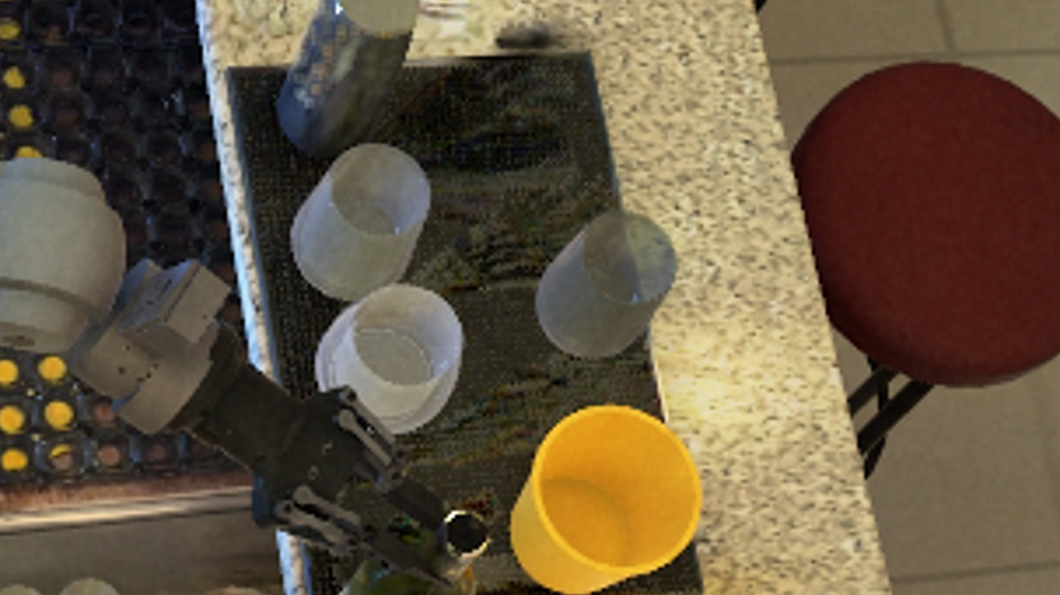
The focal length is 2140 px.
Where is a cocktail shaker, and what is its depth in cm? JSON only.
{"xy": [351, 82], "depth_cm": 152.1}
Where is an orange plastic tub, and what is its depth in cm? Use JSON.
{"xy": [571, 509], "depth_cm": 158.3}
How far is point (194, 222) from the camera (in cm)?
187.8
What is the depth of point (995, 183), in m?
2.167
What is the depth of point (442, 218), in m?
1.645
